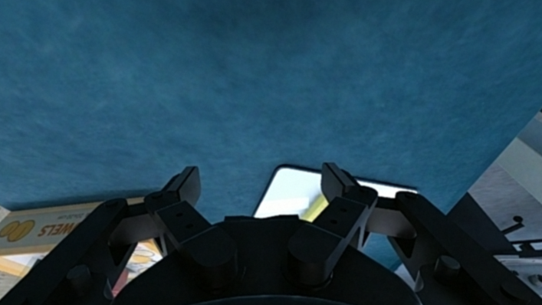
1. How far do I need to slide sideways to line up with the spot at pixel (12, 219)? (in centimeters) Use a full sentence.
The lateral move that lines the hand up with the spot at pixel (12, 219) is 37.8 centimeters left.
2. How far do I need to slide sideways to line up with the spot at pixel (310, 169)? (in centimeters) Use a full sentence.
The lateral move that lines the hand up with the spot at pixel (310, 169) is 6.5 centimeters right.
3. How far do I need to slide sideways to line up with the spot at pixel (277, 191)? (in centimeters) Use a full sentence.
The lateral move that lines the hand up with the spot at pixel (277, 191) is 2.6 centimeters right.
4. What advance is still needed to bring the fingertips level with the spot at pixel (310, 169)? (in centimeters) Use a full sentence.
Only counting the approach direction, the spot at pixel (310, 169) is forward of the fingertip plane by 11.1 centimeters.
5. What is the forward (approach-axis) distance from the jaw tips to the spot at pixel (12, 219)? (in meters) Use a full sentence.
Depth-wise, along the approach, the spot at pixel (12, 219) lies in front of the fingers by 0.137 meters.
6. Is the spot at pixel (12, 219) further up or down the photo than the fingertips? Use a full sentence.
In the photo, the spot at pixel (12, 219) appears further down.
